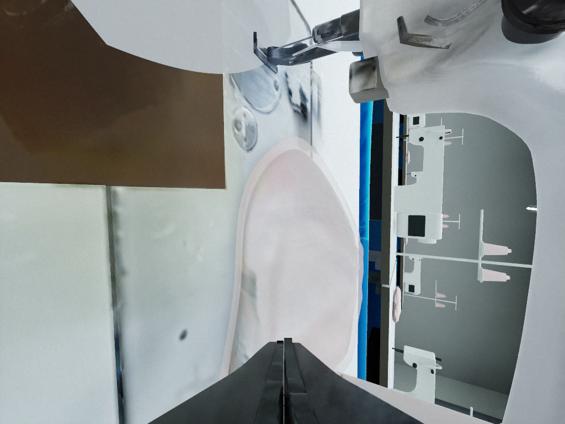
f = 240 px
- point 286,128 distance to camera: 19 cm
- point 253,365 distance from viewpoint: 5 cm
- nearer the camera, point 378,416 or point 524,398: Point 378,416
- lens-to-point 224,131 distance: 13 cm
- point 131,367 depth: 9 cm
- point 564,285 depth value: 9 cm
